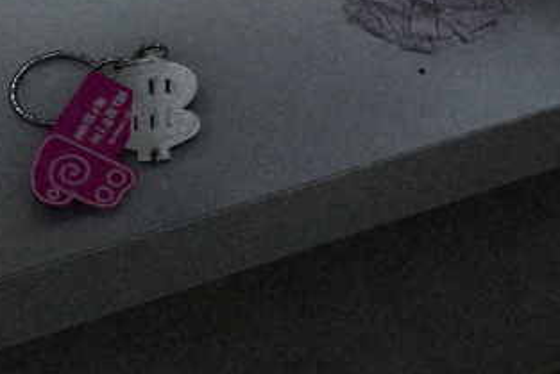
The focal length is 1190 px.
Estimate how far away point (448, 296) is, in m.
0.778
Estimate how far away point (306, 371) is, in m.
0.738
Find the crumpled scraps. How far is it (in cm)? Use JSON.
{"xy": [460, 0], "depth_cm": 40.0}
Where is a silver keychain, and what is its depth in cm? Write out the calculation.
Position in the image: (59, 169)
Endpoints: (48, 132), (200, 120)
Span in pixels = sqrt((200 - 48)**2 + (132 - 120)**2) = 152 px
Physical span ~ 4.5 cm
Distance from the camera = focal length * physical span / span in pixels = 1190 * 4.5 / 152 = 35.2 cm
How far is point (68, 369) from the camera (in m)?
0.731
